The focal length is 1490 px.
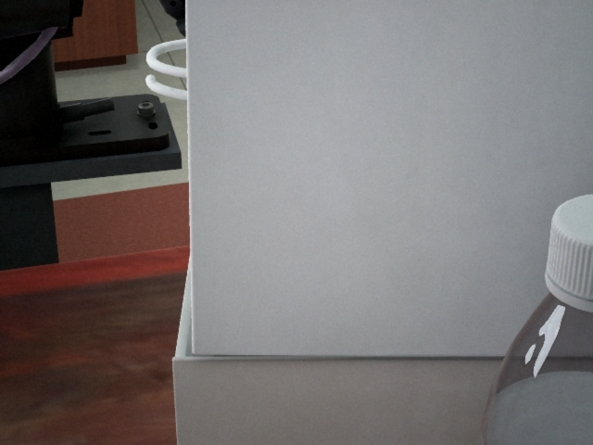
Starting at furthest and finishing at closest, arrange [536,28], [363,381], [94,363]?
[94,363]
[363,381]
[536,28]

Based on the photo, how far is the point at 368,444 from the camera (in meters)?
0.558

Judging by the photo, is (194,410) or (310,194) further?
(194,410)

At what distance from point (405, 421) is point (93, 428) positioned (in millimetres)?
215

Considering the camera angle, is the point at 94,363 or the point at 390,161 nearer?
the point at 390,161

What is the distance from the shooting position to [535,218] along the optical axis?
0.520 m

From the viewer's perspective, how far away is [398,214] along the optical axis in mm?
520

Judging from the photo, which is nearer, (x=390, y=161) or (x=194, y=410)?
(x=390, y=161)

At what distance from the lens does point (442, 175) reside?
51.6 centimetres

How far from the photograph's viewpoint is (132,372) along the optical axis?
0.757 meters

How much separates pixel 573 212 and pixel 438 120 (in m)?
0.100

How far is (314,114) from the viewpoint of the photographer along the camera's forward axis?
0.510 metres

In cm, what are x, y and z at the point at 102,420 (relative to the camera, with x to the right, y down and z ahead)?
(-9.4, 9.6, 72.2)

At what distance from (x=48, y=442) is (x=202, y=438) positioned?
6.76 inches

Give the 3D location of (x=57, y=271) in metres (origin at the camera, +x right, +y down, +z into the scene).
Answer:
(-0.135, 0.028, 0.845)

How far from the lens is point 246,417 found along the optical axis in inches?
21.75

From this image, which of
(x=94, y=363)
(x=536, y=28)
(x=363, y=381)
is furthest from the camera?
(x=94, y=363)

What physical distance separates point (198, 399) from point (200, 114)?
0.357ft

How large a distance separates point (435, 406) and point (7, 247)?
50.4 cm

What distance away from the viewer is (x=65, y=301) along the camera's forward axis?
2.679 ft

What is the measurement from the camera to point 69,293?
824 mm

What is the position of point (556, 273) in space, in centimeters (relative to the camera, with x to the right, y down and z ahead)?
(7.3, 1.4, 41.9)

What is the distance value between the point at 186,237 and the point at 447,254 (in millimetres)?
954
